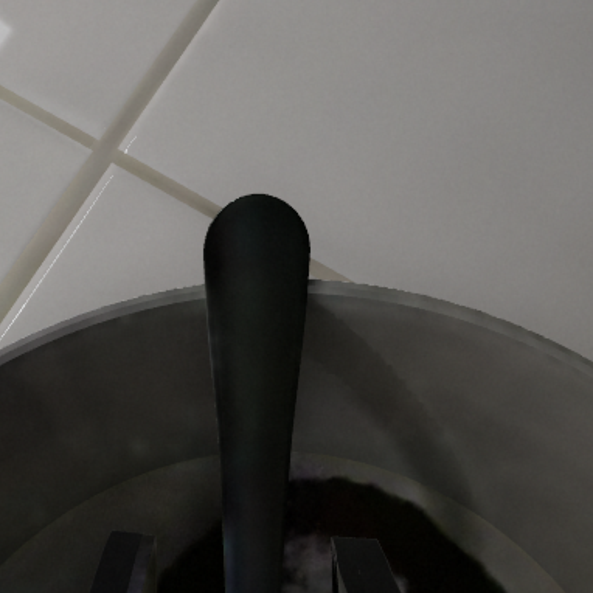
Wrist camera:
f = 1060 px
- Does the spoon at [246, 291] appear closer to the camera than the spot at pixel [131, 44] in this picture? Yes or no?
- yes
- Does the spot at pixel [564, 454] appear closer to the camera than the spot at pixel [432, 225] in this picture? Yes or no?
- yes
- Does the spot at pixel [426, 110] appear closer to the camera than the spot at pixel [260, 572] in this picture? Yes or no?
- no
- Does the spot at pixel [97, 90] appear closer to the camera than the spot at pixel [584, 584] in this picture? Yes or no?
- no
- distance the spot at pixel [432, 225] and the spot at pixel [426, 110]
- about 2.5 centimetres
